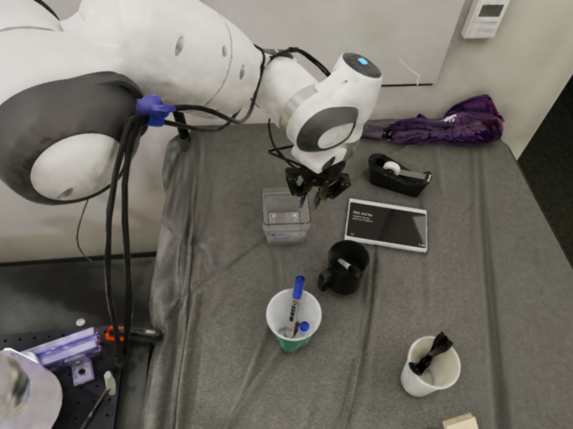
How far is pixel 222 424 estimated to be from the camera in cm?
77.2

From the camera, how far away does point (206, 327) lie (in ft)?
2.873

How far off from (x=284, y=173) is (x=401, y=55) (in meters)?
0.419

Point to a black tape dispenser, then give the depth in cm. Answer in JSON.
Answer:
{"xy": [417, 182], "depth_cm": 104.8}

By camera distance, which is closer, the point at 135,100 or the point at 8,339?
the point at 135,100

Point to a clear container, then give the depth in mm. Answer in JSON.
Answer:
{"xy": [285, 202], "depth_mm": 998}

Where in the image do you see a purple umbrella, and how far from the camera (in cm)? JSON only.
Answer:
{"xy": [466, 118], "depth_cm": 114.4}

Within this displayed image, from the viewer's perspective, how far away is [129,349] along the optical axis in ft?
2.795

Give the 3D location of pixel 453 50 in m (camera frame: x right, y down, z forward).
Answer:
(0.427, -0.418, 1.078)

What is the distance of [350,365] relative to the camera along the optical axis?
833mm

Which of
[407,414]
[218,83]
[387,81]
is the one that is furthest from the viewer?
[387,81]

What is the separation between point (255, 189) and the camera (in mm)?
1084

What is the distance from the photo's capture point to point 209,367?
2.725ft

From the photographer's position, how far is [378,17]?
3.237 feet

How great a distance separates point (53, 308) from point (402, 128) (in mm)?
924

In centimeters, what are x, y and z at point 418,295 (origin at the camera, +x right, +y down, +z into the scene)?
(28.6, 17.5, 92.2)

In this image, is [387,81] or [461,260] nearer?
[461,260]

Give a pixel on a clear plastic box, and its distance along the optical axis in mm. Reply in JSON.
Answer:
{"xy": [276, 237], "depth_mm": 952}

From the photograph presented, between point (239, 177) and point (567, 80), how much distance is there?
964 mm

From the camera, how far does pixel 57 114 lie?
306 mm

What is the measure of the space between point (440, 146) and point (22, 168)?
3.556 feet
